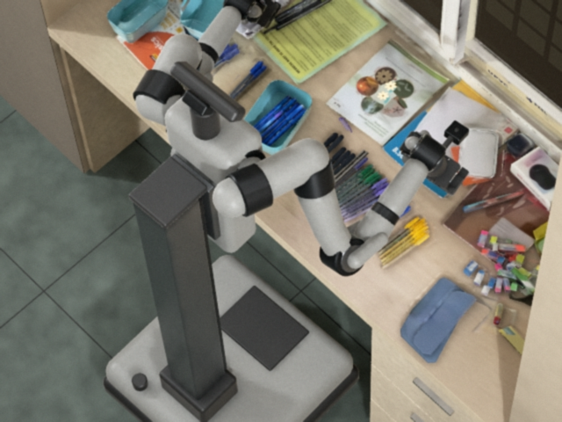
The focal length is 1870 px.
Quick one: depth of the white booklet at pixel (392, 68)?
4.58 m
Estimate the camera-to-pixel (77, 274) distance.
5.17 m
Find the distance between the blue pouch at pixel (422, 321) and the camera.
4.24 m
